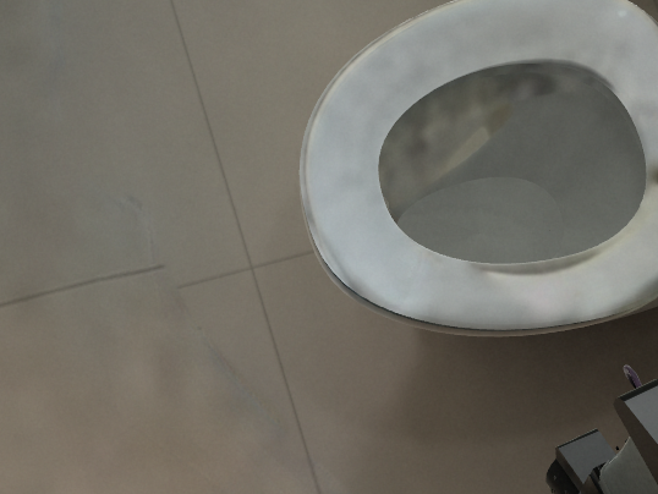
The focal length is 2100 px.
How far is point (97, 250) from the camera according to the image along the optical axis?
2.545 meters

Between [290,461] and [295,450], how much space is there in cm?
1.5

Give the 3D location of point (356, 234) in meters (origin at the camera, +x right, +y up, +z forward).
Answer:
(0.028, 0.013, 2.122)

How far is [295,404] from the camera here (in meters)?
2.508

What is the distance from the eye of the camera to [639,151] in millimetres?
2294

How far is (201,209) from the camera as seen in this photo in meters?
2.570

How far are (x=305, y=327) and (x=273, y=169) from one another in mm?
205

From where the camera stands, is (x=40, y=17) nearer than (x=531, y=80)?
No

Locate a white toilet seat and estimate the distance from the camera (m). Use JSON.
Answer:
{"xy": [410, 65], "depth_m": 2.184}

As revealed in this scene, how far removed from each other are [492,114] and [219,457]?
1.713 ft

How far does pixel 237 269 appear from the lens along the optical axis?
255.2 cm

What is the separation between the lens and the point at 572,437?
2.523 meters

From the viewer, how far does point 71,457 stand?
246.8 centimetres

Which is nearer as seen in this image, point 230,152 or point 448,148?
point 448,148

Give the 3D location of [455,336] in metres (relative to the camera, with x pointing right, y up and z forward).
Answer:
(0.154, -0.109, 2.548)

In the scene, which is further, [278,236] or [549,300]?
[278,236]

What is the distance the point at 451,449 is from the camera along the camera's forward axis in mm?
2507

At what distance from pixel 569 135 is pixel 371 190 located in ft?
1.088
